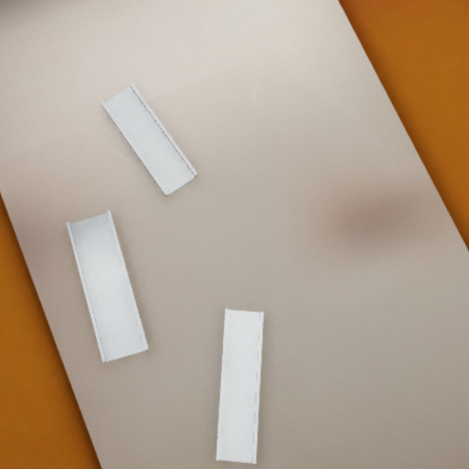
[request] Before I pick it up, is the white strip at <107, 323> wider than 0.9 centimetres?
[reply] Yep
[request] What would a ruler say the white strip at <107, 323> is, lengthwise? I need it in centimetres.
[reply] 6.1 centimetres
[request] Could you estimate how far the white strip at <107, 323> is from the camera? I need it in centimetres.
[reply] 37.1 centimetres
